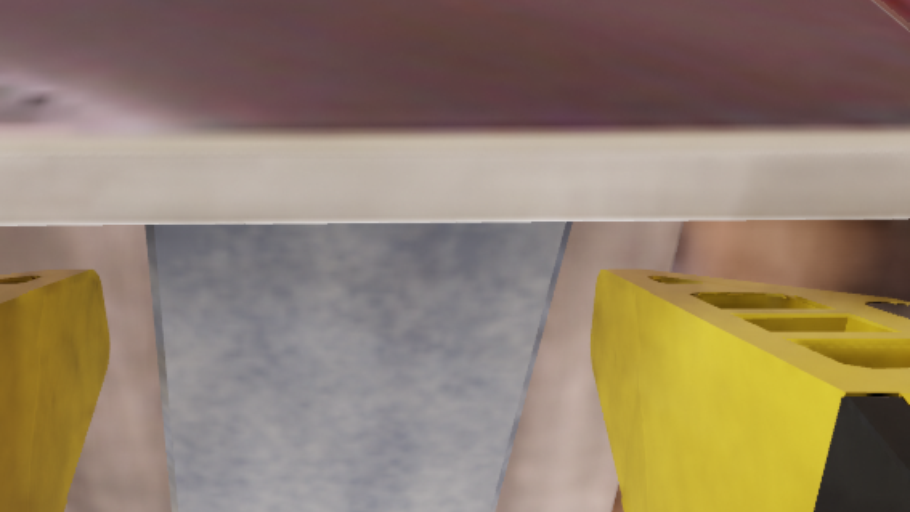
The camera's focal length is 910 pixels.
Projected onto the approach axis, the distance from the fingertips to the spot at (578, 357) comes to 3.6 centimeters.
The spot at (321, 509) lies roughly 5.5 centimeters from the fingertips.
The forward offset of the spot at (211, 361) from the gripper's fingertips along the gripper's pointing direction is 0.8 centimeters.
Measured in the wrist cam image, the spot at (211, 361)'s vertical distance from the end effector's aim line is 1.4 centimeters down.
Measured sideways from the fingers, the position of the spot at (578, 357) is 4.1 centimeters right.
The lateral correction needed for the spot at (211, 361) is to the left.
